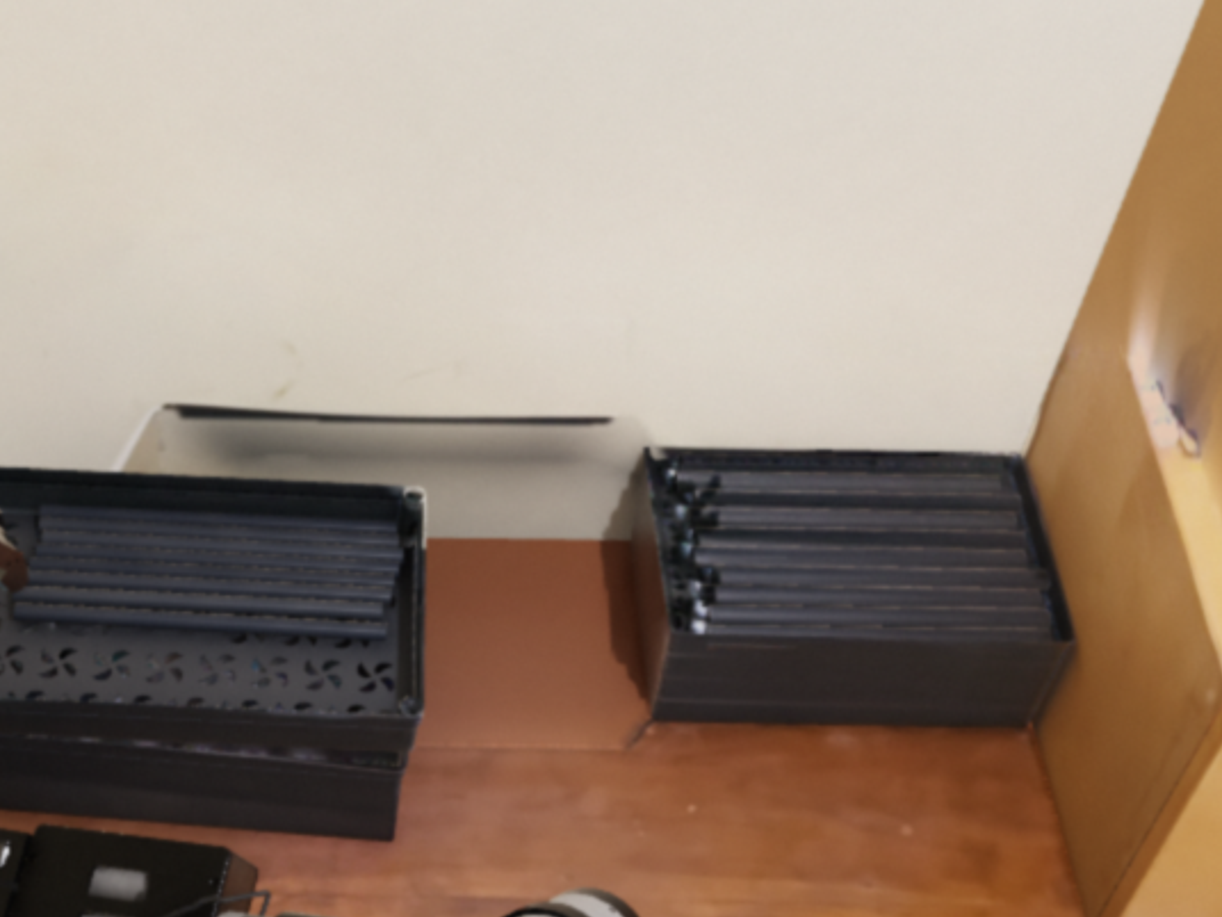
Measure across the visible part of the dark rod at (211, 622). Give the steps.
True size ~ 25.5 cm
Edge pixels: (13, 611), (384, 632)
Size in the image = sqrt((384 - 13)**2 + (632 - 611)**2) = 372 px
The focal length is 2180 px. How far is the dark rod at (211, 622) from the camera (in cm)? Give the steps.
Depth = focal length * true size / size in the image = 2180 * 25.5 / 372 = 149.4 cm
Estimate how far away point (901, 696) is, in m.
1.577
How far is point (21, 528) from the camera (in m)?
1.556
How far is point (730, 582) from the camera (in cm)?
155.9
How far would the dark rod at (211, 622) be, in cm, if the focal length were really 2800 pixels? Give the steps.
Depth = focal length * true size / size in the image = 2800 * 25.5 / 372 = 191.9 cm
